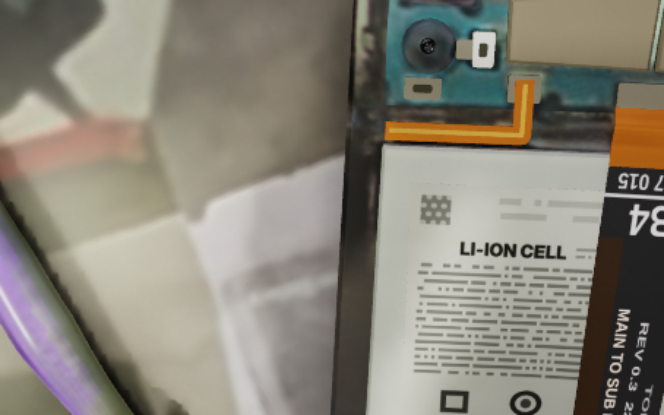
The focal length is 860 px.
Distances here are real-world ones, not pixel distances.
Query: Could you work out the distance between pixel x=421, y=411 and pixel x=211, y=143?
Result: ~64 mm
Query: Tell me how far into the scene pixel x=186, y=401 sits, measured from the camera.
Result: ~175 mm
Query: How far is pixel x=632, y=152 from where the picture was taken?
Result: ~146 mm
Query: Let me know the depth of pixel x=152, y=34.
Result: ~152 mm
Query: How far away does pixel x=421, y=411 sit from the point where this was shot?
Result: ~165 mm
